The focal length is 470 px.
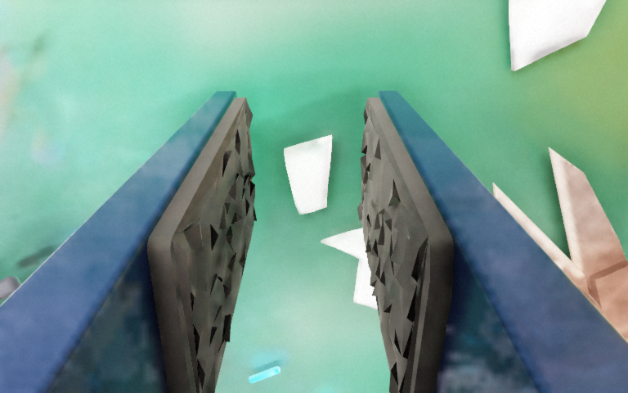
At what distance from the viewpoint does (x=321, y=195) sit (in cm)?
10.3

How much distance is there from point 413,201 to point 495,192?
61mm

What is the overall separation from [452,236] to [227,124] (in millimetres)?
40

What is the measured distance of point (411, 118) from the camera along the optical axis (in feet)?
0.224

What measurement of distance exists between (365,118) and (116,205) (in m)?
0.049

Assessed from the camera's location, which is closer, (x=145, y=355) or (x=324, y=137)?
(x=145, y=355)

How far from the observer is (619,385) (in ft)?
0.080

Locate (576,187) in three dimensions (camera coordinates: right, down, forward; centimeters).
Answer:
(5.6, -0.2, 10.0)

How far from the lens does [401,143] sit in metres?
0.061

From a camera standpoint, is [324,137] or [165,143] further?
[324,137]

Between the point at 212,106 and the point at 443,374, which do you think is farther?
the point at 212,106

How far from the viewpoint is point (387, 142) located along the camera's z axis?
0.061 metres

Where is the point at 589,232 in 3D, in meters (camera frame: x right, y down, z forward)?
(0.061, 0.008, 0.105)

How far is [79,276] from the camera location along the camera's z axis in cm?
3.3

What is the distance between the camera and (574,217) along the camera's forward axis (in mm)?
103

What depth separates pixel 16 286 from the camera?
0.106 meters

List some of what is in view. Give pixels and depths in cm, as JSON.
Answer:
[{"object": "scrap", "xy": [309, 162], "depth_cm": 10.0}]

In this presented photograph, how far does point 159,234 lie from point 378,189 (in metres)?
0.035
